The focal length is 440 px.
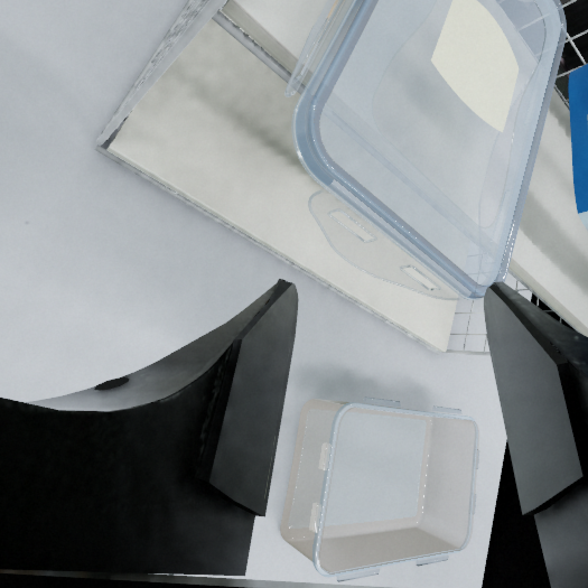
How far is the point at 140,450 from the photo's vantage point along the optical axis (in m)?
0.068

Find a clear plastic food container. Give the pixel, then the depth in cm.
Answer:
[351, 521], 42.7 cm

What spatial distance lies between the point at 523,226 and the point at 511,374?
177 mm

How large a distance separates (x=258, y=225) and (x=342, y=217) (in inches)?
3.57

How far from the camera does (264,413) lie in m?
0.121

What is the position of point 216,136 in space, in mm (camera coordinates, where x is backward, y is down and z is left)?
(-344, -125, 59)

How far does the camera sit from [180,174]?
0.328 metres

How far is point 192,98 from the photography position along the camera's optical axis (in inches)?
13.13

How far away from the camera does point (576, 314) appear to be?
29.2 cm

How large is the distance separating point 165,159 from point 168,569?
0.951 ft

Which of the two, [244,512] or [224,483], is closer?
[224,483]

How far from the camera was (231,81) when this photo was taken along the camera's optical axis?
1.154 feet

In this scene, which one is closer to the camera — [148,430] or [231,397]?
[148,430]

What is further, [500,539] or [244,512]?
[500,539]

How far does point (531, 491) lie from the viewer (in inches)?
4.13

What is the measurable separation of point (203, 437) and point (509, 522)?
1.542m

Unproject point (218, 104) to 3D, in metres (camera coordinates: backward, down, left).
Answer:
(-0.345, -0.151, 0.058)

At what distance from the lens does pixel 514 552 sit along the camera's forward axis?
1.300 m
